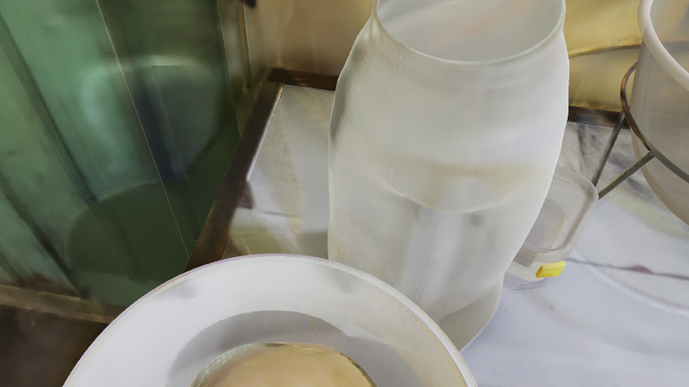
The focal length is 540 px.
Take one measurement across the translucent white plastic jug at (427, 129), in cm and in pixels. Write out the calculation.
Actual size ≈ 14.2 cm
Edges: (336, 89), (550, 183)
Size in pixels = sqrt((550 - 336)^2 + (183 - 89)^2) = 234 px
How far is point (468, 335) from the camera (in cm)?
45.0
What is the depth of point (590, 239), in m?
0.550
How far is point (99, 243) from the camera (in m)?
1.285
